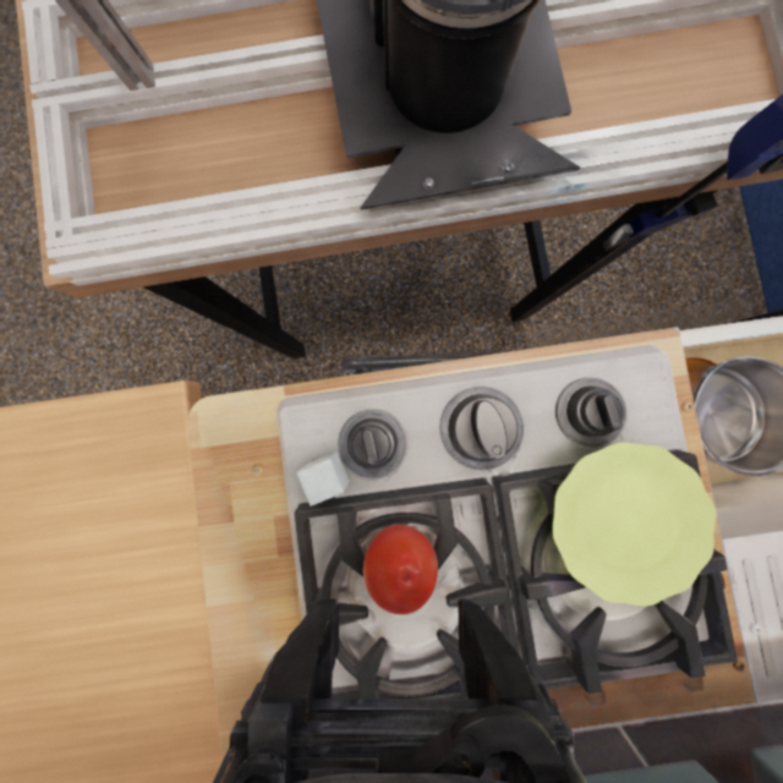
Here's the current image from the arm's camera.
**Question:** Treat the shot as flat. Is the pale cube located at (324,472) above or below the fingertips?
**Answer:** above

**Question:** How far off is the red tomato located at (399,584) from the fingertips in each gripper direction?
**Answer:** 1 mm to the right, 5 mm up, 22 mm forward

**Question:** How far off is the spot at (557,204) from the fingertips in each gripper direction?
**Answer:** 133 mm to the right, 267 mm up, 84 mm forward

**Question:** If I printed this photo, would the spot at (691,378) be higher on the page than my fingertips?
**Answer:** yes

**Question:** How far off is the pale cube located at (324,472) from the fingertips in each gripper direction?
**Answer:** 45 mm to the left, 58 mm up, 47 mm forward

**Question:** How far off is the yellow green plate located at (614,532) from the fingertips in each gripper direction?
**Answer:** 134 mm to the right, 22 mm up, 45 mm forward

